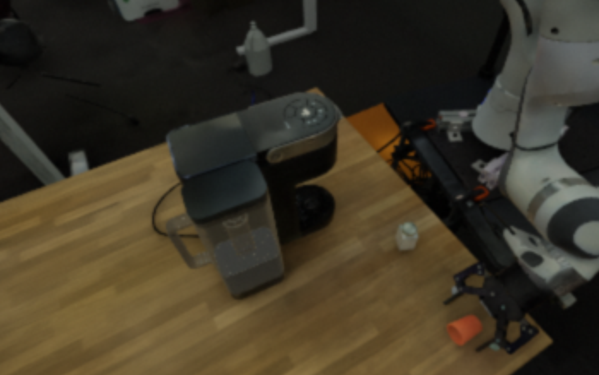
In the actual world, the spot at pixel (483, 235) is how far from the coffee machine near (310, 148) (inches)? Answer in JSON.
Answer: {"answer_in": 18.5}
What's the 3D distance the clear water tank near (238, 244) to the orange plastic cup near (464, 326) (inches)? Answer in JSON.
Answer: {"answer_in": 17.3}
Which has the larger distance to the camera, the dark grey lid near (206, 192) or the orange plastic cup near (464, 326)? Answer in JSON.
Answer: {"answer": "orange plastic cup"}
